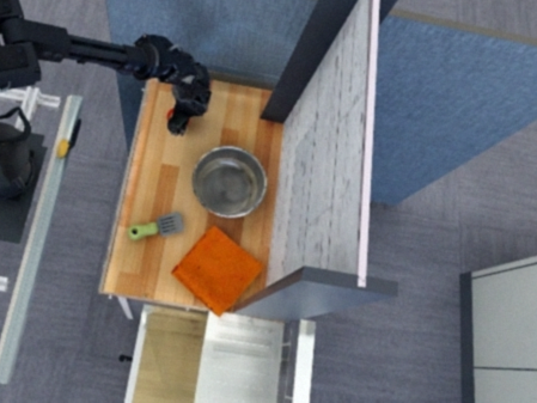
- is the orange cloth thinner than 7.7 centimetres across
True or false?
- False
- The silver bowl less wide than 9 centimetres? True or false?
- False
- How much distance lies between the orange cloth near (213, 270) and the silver bowl near (240, 193), point to point? [cm] Round it. Spell it out.
- Fourteen centimetres
